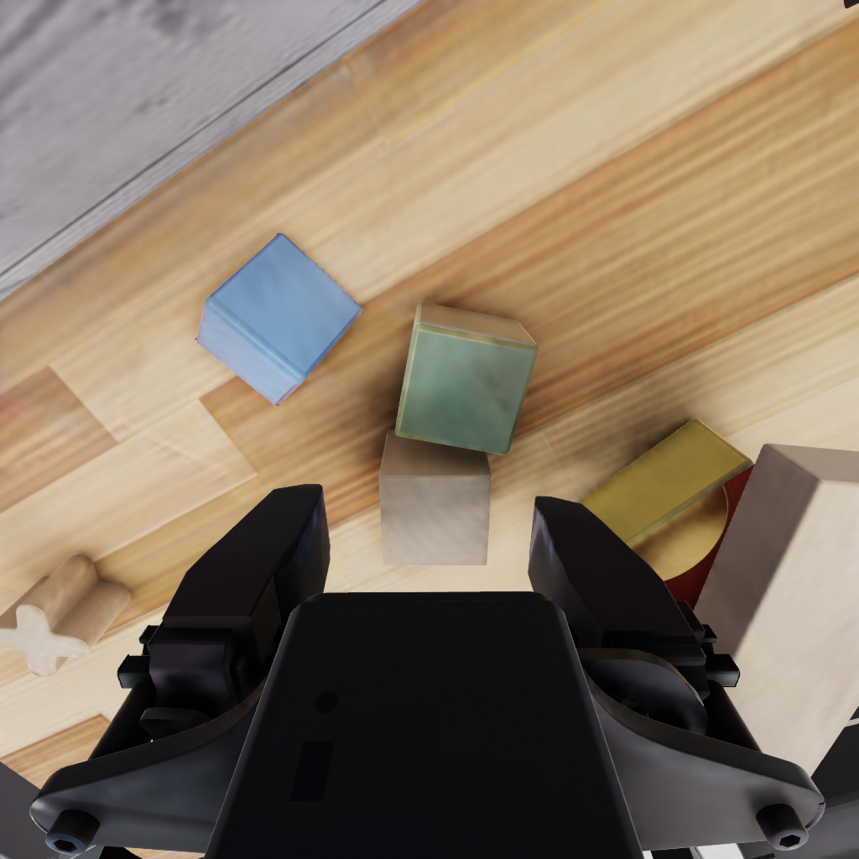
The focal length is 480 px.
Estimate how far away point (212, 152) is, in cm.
12.0
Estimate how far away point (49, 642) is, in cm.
15.4
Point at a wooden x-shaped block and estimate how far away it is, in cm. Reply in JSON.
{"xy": [69, 615], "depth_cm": 16.0}
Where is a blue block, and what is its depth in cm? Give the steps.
Pixel: (303, 306)
Edge pixels: (228, 368), (321, 269)
Span in pixels = √((321 − 228)² + (368 − 269)²) = 136 px
Physical span ≈ 3.9 cm
Depth = focal length × physical span / span in pixels = 480 × 3.9 / 136 = 13.8 cm
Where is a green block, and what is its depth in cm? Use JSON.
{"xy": [463, 367], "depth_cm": 11.2}
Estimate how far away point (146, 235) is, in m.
0.13
